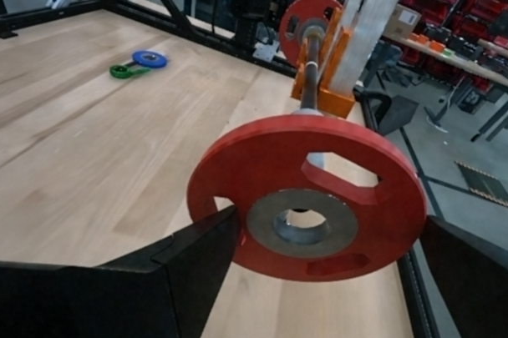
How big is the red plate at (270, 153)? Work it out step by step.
Real size ≈ 8.8 cm
Edges: (186, 198), (425, 198)
Size in the image = 425 − 186 = 239 px
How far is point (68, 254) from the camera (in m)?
0.237
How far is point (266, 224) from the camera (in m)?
0.105
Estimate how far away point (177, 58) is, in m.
0.583
